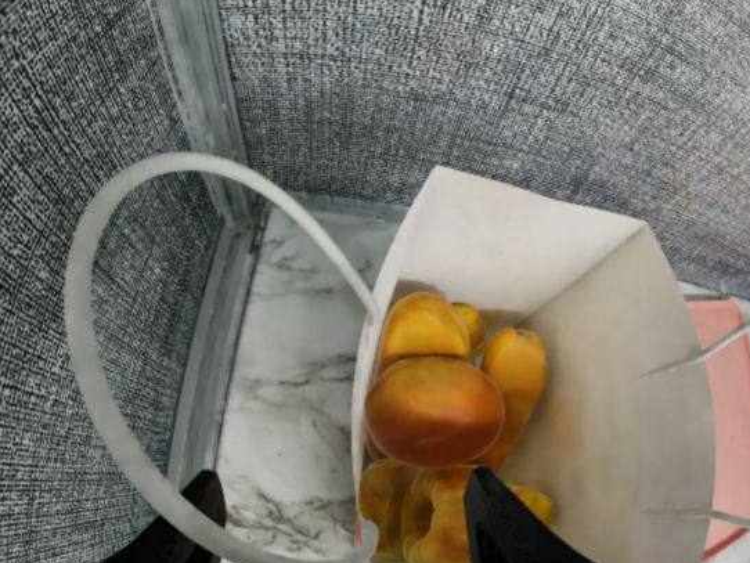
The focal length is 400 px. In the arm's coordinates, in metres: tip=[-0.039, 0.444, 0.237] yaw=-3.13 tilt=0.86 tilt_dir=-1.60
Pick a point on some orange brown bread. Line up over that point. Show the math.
Orange brown bread: pixel (433, 429)
Where the gripper would land: (332, 462)
Offset right in the picture ≈ 0.058 m
Offset up in the picture ≈ 0.021 m
Picture right, in the arm's axes = (cos(yaw), sin(yaw)) = (cos(-3.13), sin(-3.13)) = (-1.000, -0.012)
Picture up, in the arm's axes = (-sin(yaw), cos(yaw)) = (0.012, -1.000)
Move = offset right × picture right + offset up × picture up = 0.058 × (-1.000, -0.012) + 0.021 × (0.012, -1.000) = (-0.058, -0.022) m
Goal = tip + move = (-0.039, 0.444) + (-0.058, -0.022) = (-0.097, 0.422) m
Distance to move = √((-0.058)² + (-0.022)²) = 0.062 m
Lined up already (within 0.02 m)? 0.062 ≥ 0.02, so no
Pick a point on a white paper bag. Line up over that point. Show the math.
White paper bag: pixel (639, 497)
Where the gripper would land: (332, 462)
Offset right in the picture ≈ 0.158 m
Offset up in the picture ≈ -0.034 m
Picture right, in the arm's axes = (cos(yaw), sin(yaw)) = (cos(-3.13), sin(-3.13)) = (-1.000, -0.012)
Picture up, in the arm's axes = (-sin(yaw), cos(yaw)) = (0.012, -1.000)
Move = offset right × picture right + offset up × picture up = 0.158 × (-1.000, -0.012) + (-0.034) × (0.012, -1.000) = (-0.158, 0.032) m
Goal = tip + move = (-0.039, 0.444) + (-0.158, 0.032) = (-0.197, 0.476) m
Distance to move = √((-0.158)² + 0.032²) = 0.161 m
Lined up already (within 0.02 m)? 0.161 ≥ 0.02, so no
